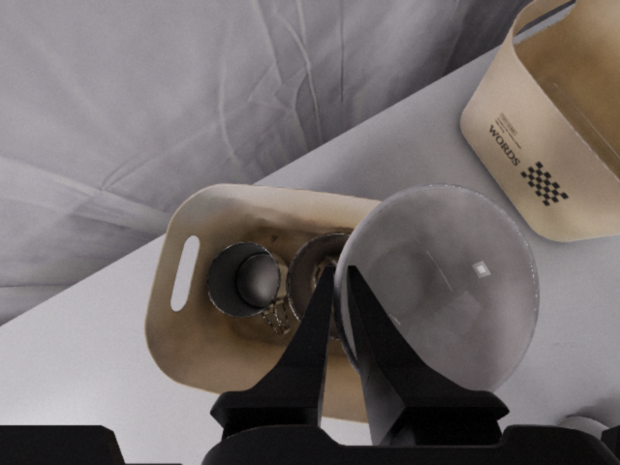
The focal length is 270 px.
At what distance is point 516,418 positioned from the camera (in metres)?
0.314

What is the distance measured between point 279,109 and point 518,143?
0.311 m

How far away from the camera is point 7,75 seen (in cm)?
21.9

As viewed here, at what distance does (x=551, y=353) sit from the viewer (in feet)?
1.055

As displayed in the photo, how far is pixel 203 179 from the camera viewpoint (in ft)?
1.559

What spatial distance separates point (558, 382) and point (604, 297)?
120mm

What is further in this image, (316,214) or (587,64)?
(587,64)

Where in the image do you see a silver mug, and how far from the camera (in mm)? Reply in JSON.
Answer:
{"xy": [250, 284], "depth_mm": 375}

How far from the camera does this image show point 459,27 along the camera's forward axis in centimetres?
42.2

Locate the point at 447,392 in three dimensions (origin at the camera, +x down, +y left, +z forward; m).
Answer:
(0.043, -0.037, 0.072)

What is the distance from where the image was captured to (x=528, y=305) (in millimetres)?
144

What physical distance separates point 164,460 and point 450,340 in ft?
1.315

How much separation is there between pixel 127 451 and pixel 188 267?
24.5 cm

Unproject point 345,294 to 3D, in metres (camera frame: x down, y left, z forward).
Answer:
(0.037, -0.021, 0.158)

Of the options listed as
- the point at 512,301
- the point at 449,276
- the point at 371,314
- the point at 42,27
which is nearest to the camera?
the point at 371,314

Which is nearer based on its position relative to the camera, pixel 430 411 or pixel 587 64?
pixel 430 411

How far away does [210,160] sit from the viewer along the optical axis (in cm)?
43.7

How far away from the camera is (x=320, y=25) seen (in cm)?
31.6
